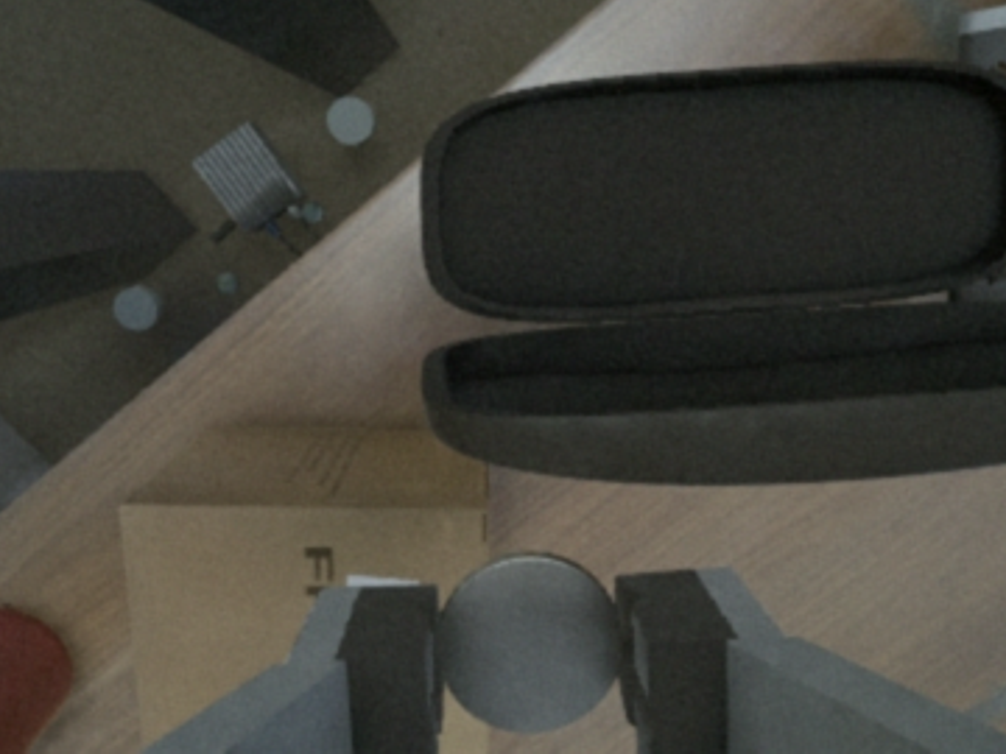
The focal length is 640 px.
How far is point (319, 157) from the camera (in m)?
1.160
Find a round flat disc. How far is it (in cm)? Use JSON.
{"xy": [518, 646], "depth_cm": 8.2}
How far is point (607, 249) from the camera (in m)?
0.180
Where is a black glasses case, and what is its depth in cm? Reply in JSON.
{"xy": [711, 210], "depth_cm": 18.0}
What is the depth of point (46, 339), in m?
1.227
